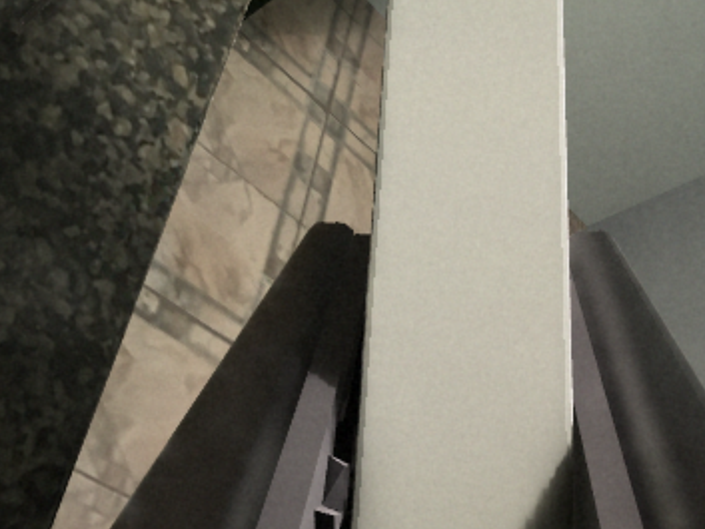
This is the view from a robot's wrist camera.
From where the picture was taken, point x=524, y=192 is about 6.2cm away.
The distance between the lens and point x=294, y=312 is 6.8cm.
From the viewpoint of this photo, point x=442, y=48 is 6.7cm away.
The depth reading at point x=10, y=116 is 51.9cm.
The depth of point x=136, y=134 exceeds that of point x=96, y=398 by 8.3cm.
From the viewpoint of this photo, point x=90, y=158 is 54.7cm away.
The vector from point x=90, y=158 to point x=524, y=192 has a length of 51.0cm.
